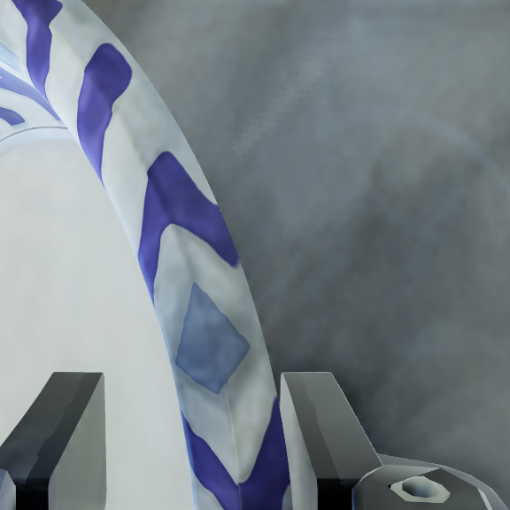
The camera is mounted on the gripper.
How much more forward travel do the fingers need to be level with the spot at [300, 80]? Answer in cm. Just the number.

2.2

What's the approach distance from the fingertips to the spot at [279, 151]? Answer in cm. Just the number.

2.3

Determine whether the gripper is lined up with the spot at [279, 151] to a tolerance of 2 cm. Yes or no?

no

